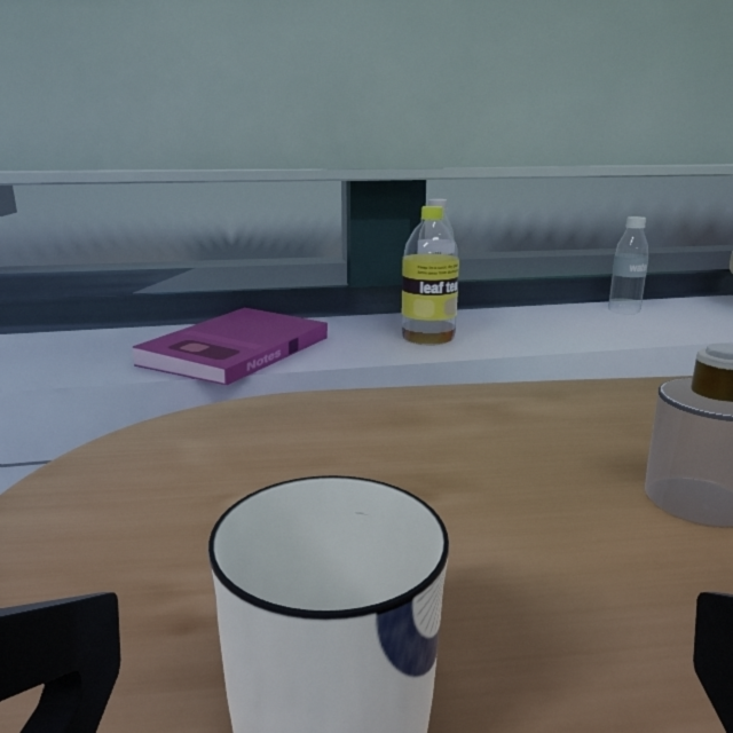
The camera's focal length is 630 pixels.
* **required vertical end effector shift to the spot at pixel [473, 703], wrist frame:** 11.2 cm down
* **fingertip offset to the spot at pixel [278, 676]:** 3.3 cm to the left, 5.3 cm down, 6.9 cm forward
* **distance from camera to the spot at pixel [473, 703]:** 26.2 cm
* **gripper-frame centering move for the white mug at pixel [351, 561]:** 1.3 cm to the left, 5.1 cm down
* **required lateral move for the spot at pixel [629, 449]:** right
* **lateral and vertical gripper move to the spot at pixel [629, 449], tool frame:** 19.7 cm to the right, 6.2 cm down
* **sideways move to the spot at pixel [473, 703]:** 3.8 cm to the right
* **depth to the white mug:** 25.7 cm
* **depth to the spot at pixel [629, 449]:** 48.9 cm
